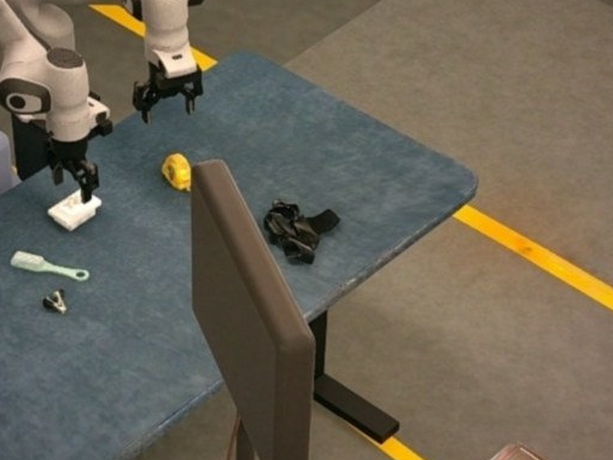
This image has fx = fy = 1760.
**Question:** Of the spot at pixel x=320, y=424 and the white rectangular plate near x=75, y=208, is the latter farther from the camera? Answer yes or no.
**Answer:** no

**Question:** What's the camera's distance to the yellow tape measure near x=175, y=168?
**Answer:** It's roughly 12.2 ft from the lens.

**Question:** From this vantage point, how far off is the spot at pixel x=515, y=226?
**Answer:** Estimated at 16.0 ft.

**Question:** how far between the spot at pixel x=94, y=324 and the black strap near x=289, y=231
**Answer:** I get 1.5 ft.

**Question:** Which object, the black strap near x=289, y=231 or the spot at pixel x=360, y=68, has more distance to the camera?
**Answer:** That's the spot at pixel x=360, y=68.

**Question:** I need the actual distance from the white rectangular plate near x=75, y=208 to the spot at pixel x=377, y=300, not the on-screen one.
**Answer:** ~4.0 ft

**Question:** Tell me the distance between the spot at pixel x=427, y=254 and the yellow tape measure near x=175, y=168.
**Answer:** Looks like 4.0 ft.

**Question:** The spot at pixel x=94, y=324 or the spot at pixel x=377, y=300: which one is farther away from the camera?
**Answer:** I'd go with the spot at pixel x=377, y=300.

